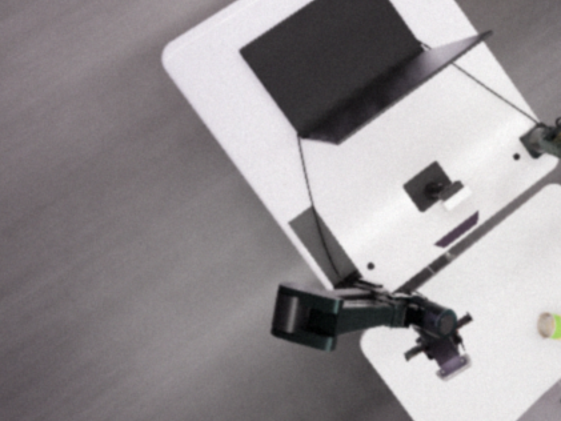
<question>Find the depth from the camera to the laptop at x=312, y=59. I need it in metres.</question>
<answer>1.03</answer>
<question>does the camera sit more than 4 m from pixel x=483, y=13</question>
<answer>No</answer>
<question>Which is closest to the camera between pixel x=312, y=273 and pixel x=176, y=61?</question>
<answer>pixel x=176, y=61</answer>
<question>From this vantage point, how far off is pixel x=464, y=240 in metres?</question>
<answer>1.84</answer>
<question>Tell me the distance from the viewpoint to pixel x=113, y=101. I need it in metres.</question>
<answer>1.75</answer>
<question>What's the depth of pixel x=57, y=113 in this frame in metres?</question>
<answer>1.74</answer>
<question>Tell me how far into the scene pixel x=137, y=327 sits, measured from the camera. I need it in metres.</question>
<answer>1.76</answer>
